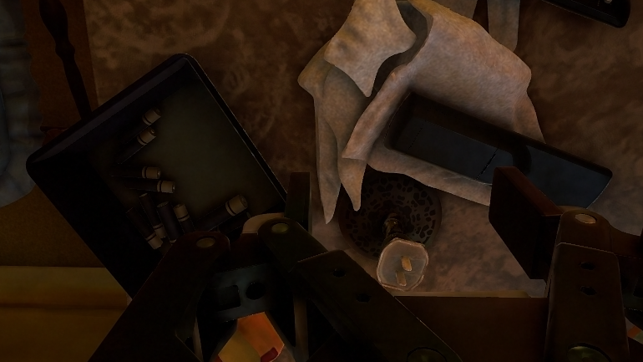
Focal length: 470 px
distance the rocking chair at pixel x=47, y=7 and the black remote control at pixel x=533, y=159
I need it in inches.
Around 27.2 in
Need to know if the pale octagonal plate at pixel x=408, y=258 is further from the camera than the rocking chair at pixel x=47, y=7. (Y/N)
N
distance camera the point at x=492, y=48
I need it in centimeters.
Around 32.3 cm
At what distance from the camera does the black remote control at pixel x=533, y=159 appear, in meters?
Around 0.381 m
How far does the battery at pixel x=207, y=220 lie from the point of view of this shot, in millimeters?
Around 425 mm
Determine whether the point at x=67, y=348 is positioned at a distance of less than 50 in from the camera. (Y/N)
Y
